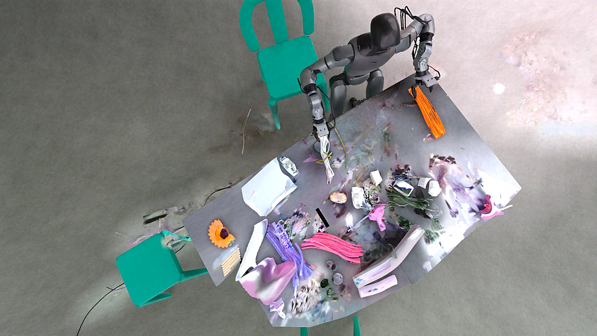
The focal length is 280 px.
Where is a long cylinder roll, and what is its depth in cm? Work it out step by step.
Pixel: (410, 242)
Opposite edges: (357, 287), (422, 228)
Apparent size = √((422 - 357)² + (287 - 228)²) = 88 px
Actual size ≈ 41.9 cm
Distance from the camera = focal length · actual size / apparent size = 280 · 41.9 / 88 = 133.3 cm
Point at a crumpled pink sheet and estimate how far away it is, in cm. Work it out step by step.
Pixel: (262, 285)
Opposite edges: (243, 257), (293, 275)
Apparent size = √((293 - 243)² + (275 - 257)²) = 53 px
Actual size ≈ 26.2 cm
Distance from the camera = focal length · actual size / apparent size = 280 · 26.2 / 53 = 138.4 cm
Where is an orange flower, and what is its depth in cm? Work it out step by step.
Pixel: (221, 234)
Opposite edges: (210, 225), (228, 245)
Apparent size = √((228 - 210)² + (245 - 225)²) = 27 px
Actual size ≈ 13.7 cm
Distance from the camera = focal length · actual size / apparent size = 280 · 13.7 / 27 = 142.1 cm
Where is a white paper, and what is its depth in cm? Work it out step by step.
Pixel: (272, 182)
Opposite edges: (249, 206), (284, 174)
Apparent size = √((284 - 249)² + (206 - 174)²) = 47 px
Actual size ≈ 24.8 cm
Distance from the camera = focal length · actual size / apparent size = 280 · 24.8 / 47 = 147.7 cm
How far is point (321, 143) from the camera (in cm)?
148.7
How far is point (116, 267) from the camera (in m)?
2.24
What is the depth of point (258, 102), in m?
2.43
